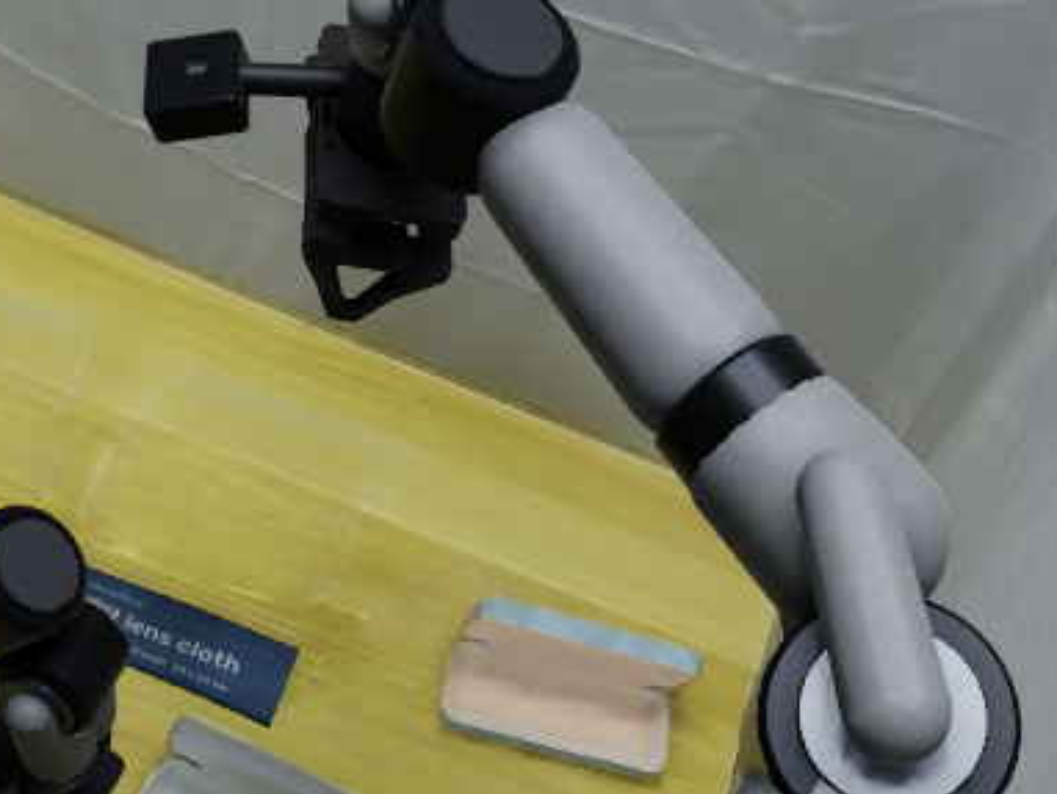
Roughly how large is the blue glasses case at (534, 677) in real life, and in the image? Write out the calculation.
Actual span ≈ 15.8 cm
Endpoints: (450, 655), (671, 715)
Apparent span = √((671 - 450)² + (715 - 655)²) = 229 px
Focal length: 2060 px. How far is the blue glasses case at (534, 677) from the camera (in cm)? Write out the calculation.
Distance from the camera = focal length × actual span / apparent span = 2060 × 15.8 / 229 = 142.1 cm
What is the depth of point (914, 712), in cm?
65.1
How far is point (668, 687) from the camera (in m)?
1.420
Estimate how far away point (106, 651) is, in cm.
103.0
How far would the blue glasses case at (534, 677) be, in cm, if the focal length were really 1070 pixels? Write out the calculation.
Distance from the camera = focal length × actual span / apparent span = 1070 × 15.8 / 229 = 73.8 cm
